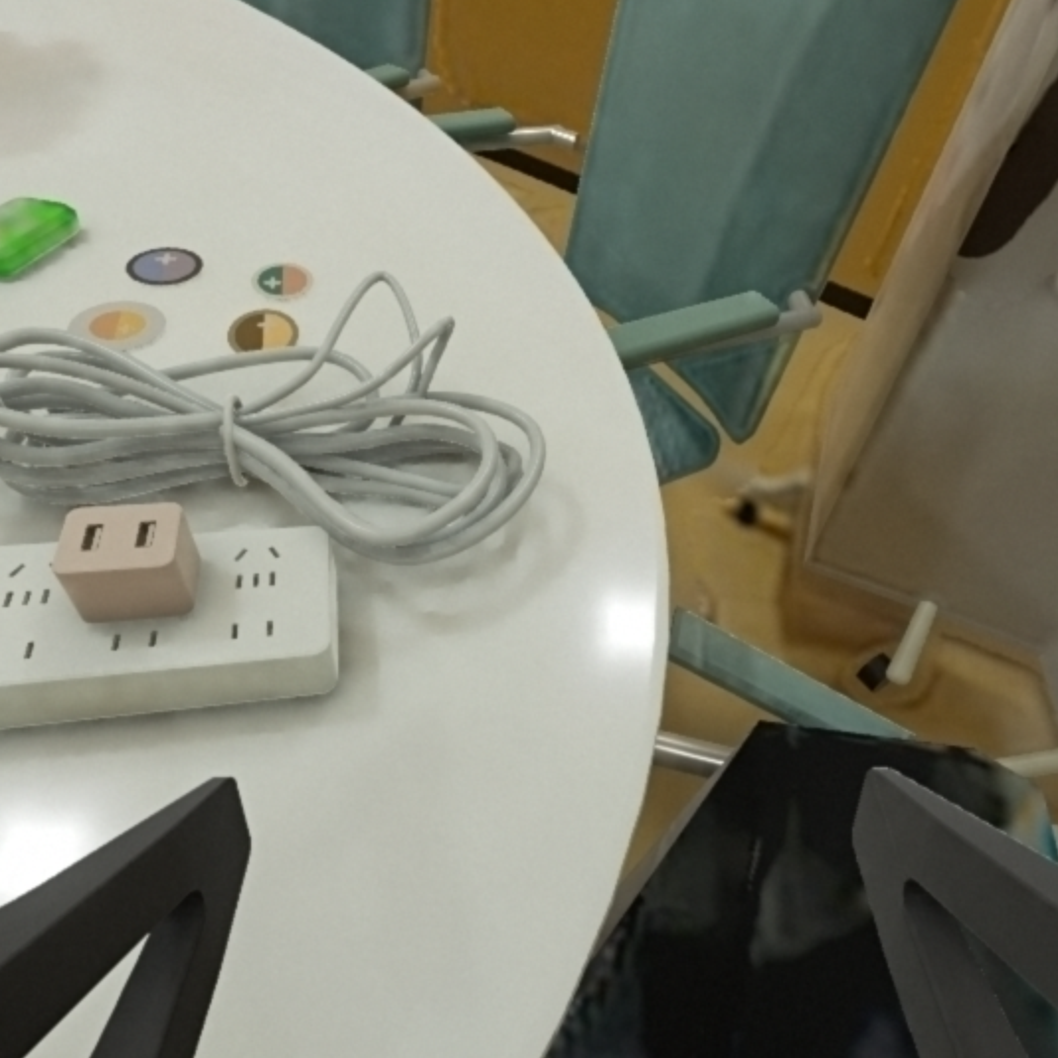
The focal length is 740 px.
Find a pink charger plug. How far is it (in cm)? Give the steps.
Location: (135, 578)
Edges: (123, 504), (129, 620)
Span in pixels = √((129 − 123)² + (620 − 504)²) = 116 px
Actual span ≈ 4.3 cm
Distance = focal length × actual span ÷ span in pixels = 740 × 4.3 ÷ 116 = 27.4 cm
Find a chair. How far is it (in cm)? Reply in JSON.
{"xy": [708, 119], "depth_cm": 89.0}
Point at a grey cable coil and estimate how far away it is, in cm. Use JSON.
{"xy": [74, 422], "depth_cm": 31.1}
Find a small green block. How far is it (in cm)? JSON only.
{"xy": [28, 222], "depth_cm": 48.6}
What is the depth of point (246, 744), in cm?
28.5
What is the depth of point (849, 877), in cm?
36.3
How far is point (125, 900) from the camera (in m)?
0.076
